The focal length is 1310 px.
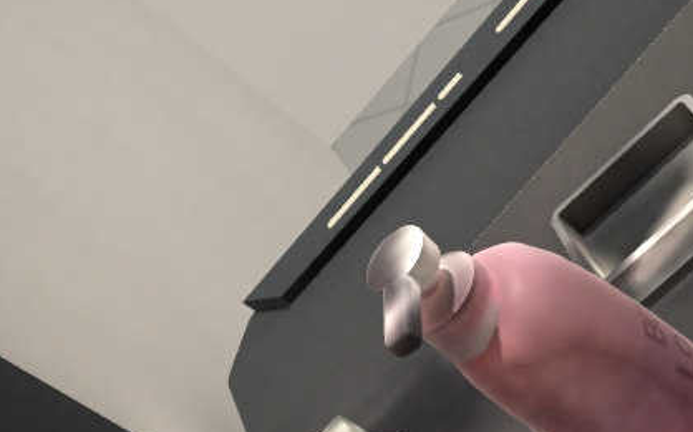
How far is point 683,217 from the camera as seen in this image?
23.67 inches

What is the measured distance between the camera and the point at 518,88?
2.700 feet

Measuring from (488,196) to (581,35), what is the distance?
117mm

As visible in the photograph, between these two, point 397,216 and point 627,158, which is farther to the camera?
point 397,216

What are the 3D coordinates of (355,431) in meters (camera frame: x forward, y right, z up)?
(0.717, 0.005, -0.118)

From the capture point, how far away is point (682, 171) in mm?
650

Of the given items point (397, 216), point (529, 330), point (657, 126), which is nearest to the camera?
point (529, 330)

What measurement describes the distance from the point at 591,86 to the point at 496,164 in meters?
0.074

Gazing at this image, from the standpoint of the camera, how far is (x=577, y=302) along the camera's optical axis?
0.405m

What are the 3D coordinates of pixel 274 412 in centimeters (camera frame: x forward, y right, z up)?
(82.2, -4.5, -12.3)

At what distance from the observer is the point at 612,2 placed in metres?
0.798

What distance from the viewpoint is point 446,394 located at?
2.299 feet

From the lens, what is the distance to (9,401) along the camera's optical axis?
2.098 ft

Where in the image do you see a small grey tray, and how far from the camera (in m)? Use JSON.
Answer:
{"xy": [605, 230], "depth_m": 0.668}

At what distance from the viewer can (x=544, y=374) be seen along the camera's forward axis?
403 millimetres

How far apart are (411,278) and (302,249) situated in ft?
1.662

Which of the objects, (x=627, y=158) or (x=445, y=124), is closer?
(x=627, y=158)

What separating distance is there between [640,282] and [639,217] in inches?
1.96
